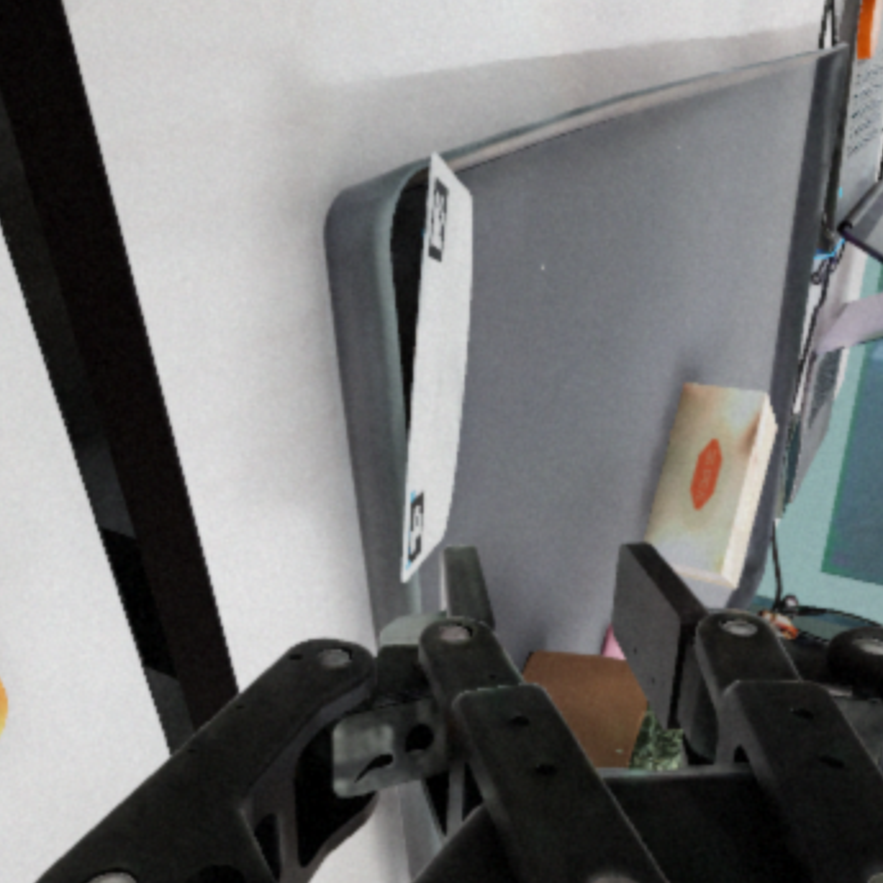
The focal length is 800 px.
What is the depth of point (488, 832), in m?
0.09
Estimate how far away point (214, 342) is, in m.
0.20
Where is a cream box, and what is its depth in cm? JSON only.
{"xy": [707, 506], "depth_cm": 57.9}
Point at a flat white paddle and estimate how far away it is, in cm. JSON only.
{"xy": [442, 411], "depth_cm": 26.8}
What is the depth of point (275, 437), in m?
0.23
